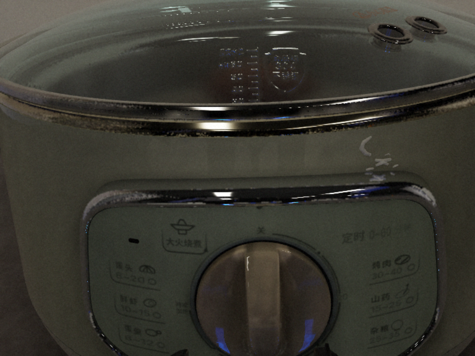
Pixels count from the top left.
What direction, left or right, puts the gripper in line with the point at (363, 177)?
right
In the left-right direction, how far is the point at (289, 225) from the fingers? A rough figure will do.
right 0.01 m
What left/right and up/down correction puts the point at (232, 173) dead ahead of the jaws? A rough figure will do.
left 0.01 m, up 0.04 m
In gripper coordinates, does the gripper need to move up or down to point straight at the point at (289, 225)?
up
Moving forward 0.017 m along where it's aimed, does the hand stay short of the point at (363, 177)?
yes
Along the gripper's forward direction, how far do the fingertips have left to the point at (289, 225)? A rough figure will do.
roughly 0.02 m
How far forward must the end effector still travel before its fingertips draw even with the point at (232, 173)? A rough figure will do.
roughly 0.03 m
